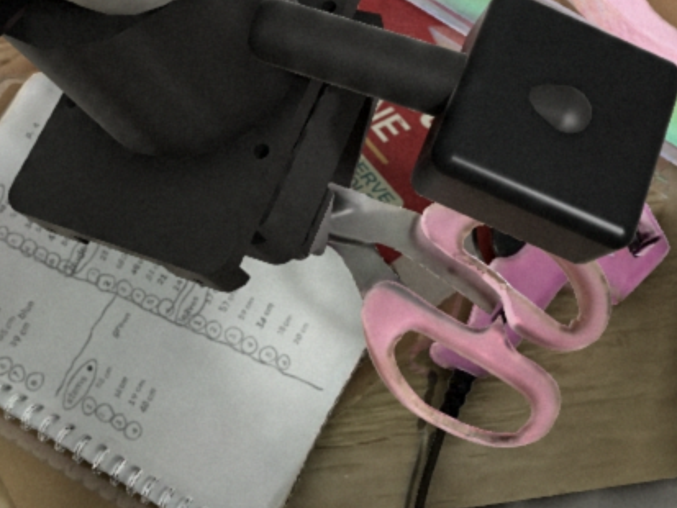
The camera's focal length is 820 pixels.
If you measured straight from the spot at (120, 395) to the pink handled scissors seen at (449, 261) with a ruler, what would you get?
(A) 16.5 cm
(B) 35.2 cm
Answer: A
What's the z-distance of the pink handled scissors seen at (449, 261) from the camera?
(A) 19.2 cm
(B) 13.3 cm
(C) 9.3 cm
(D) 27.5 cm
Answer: D
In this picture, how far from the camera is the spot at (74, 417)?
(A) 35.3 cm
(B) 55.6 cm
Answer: A
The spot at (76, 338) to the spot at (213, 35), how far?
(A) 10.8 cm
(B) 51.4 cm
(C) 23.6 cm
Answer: C
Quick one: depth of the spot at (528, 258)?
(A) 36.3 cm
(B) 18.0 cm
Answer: A
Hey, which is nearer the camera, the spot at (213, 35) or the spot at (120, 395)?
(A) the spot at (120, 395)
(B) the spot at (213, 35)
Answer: B
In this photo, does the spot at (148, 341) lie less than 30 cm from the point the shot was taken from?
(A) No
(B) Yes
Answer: A
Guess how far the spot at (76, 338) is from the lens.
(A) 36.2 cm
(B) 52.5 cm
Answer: A
